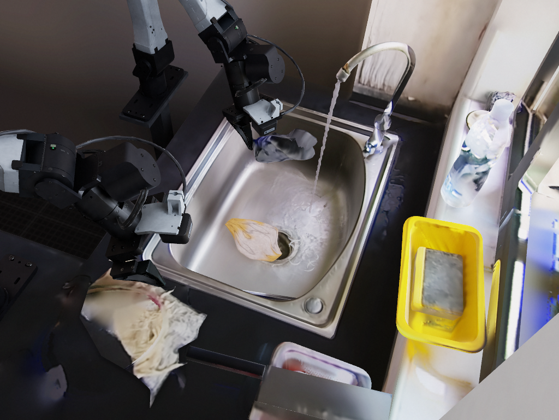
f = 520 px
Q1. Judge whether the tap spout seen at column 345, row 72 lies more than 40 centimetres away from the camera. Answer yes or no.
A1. yes

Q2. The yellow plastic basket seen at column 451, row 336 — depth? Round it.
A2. about 81 centimetres

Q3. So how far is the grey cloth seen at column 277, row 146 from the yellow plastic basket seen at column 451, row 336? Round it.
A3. about 49 centimetres

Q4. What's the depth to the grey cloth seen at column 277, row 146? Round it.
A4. about 105 centimetres

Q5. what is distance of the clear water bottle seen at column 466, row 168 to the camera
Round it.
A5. about 88 centimetres

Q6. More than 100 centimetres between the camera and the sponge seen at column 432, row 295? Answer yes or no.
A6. no

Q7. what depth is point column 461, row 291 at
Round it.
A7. about 82 centimetres

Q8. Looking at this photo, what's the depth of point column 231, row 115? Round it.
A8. about 110 centimetres

